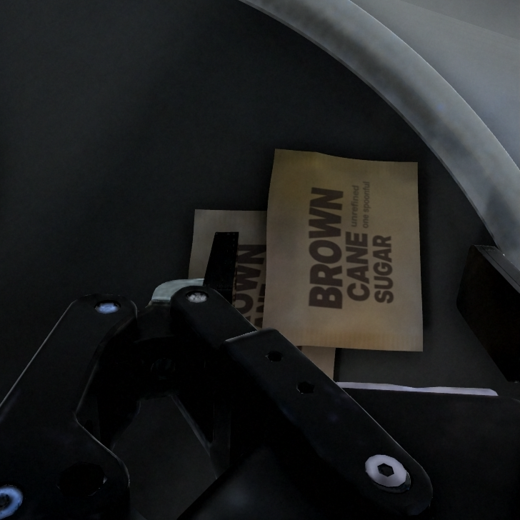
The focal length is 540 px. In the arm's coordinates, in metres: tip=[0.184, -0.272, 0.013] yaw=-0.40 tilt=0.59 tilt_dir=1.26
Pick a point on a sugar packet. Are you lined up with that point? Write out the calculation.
Sugar packet: pixel (332, 243)
Where the gripper would land: (343, 260)
Gap right in the picture ~ -0.004 m
Gap up in the picture ~ 0.006 m
Picture right, in the arm's axes = (cos(yaw), sin(yaw)) = (cos(-0.40), sin(-0.40)) = (0.921, -0.389)
Picture up, in the arm's axes = (-sin(yaw), cos(yaw)) = (0.389, 0.921)
Move = gap right * picture right + gap up * picture up = -0.004 * (0.921, -0.389) + 0.006 * (0.389, 0.921) = (-0.001, 0.007) m
Goal = tip + move = (0.184, -0.272) + (-0.001, 0.007) = (0.183, -0.265) m
Distance to move = sqrt((-0.001)**2 + 0.007**2) = 0.007 m
Lined up (within 0.02 m)? 0.007 < 0.02, so yes
